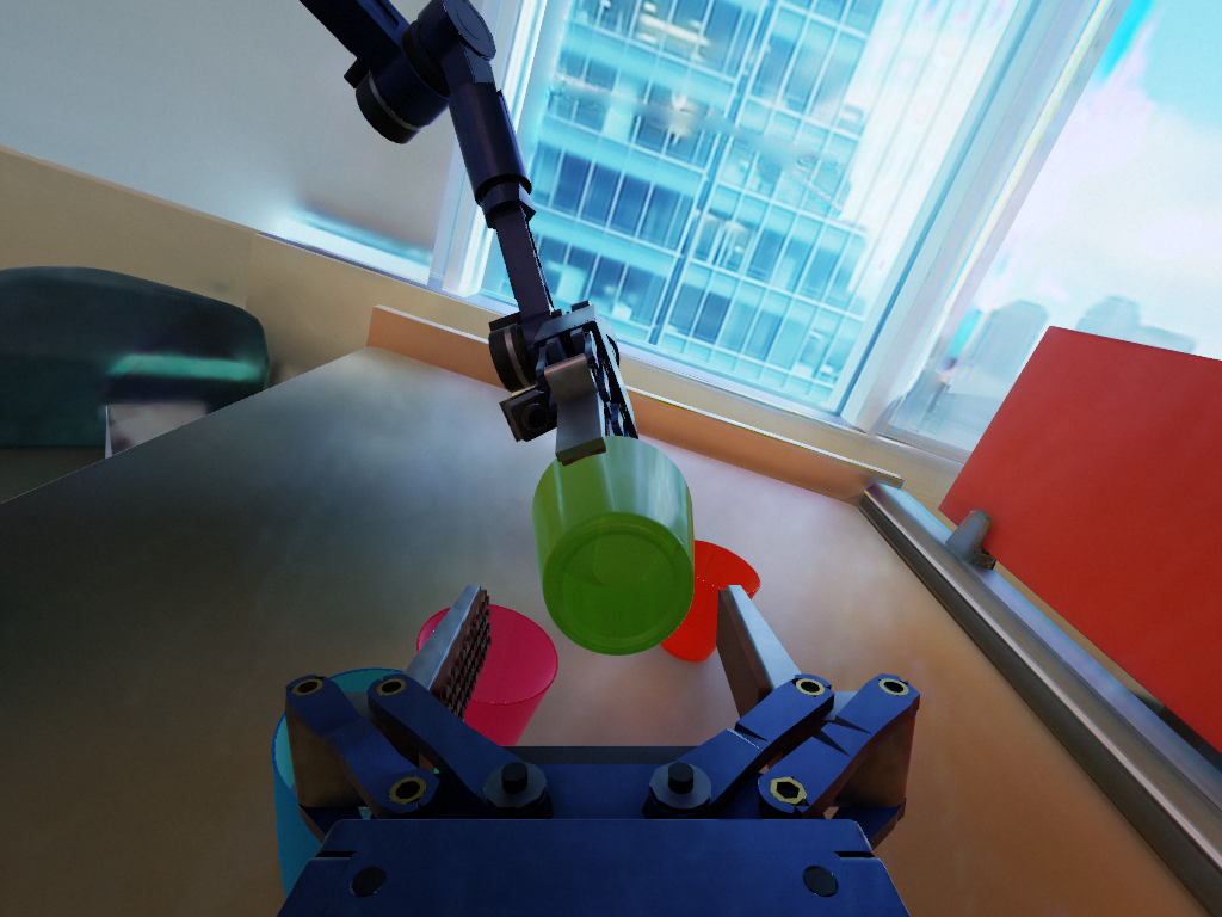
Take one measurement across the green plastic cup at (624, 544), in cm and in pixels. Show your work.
True size ≈ 5.8 cm
Edge pixels: (535, 550), (694, 541)
Size in pixels = √((694 − 535)² + (550 − 541)²) = 159 px
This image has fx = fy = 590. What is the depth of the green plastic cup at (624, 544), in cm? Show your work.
Distance = focal length × true size ÷ size in pixels = 590 × 5.8 ÷ 159 = 21.5 cm
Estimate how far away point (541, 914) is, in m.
0.075
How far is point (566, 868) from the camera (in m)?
0.081
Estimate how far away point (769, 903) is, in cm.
7.6
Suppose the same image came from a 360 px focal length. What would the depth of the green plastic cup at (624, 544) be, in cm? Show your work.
Distance = focal length × true size ÷ size in pixels = 360 × 5.8 ÷ 159 = 13.1 cm
